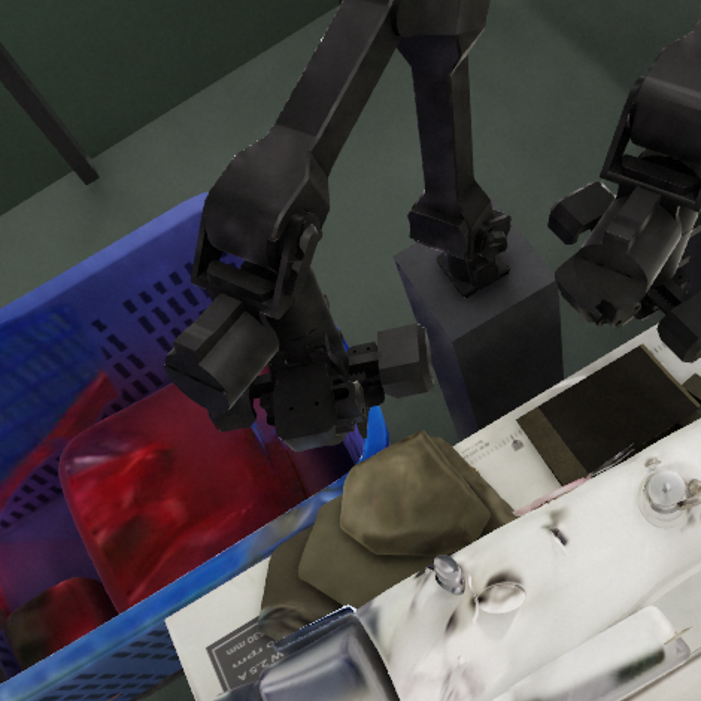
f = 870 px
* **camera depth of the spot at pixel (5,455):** 129.5 cm.
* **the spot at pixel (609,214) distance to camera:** 62.6 cm.
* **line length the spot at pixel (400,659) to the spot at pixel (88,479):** 69.1 cm.
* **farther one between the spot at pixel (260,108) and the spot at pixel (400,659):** The spot at pixel (260,108).
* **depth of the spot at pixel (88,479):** 119.3 cm.
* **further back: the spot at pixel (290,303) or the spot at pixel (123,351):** The spot at pixel (123,351).
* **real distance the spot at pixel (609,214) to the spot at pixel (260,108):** 168.4 cm.
